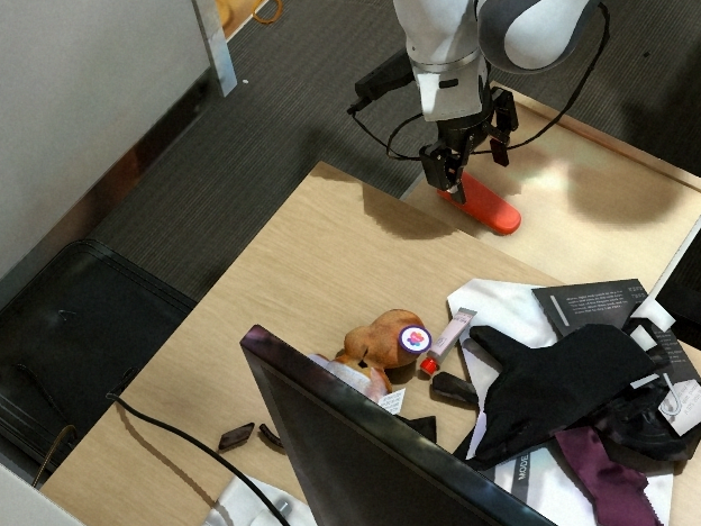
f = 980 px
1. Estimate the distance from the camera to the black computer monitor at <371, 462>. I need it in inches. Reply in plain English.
From the viewpoint of this photo, the black computer monitor at <371, 462> is 20.4 inches away.
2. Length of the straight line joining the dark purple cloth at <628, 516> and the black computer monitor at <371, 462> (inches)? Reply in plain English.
The direct distance between the dark purple cloth at <628, 516> and the black computer monitor at <371, 462> works out to 20.7 inches.
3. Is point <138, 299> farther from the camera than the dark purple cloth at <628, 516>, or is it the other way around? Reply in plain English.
Of the pair point <138, 299> and the dark purple cloth at <628, 516>, the one farther out is point <138, 299>.
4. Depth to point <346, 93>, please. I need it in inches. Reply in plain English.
The camera depth at point <346, 93> is 91.4 inches.
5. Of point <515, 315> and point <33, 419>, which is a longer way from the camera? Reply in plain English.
For point <515, 315> versus point <33, 419>, the deeper object is point <33, 419>.
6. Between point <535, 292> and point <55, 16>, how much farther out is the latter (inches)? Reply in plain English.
The range offset of point <55, 16> beyond point <535, 292> is 26.9 inches.
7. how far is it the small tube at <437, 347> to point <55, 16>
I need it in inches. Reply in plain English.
The small tube at <437, 347> and point <55, 16> are 43.5 inches apart.
